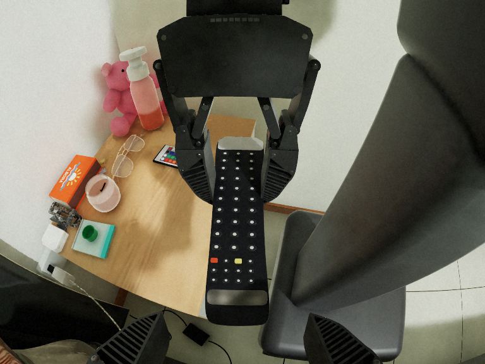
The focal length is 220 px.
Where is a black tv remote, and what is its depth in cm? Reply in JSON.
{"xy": [233, 272], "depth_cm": 15.5}
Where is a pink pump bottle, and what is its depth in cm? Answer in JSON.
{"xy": [150, 118], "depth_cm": 51.6}
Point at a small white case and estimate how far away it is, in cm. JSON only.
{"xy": [55, 242], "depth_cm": 32.8}
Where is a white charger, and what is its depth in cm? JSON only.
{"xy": [66, 277], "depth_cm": 36.0}
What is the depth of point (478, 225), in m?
0.11
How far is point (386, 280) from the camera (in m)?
0.23
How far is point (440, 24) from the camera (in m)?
0.08
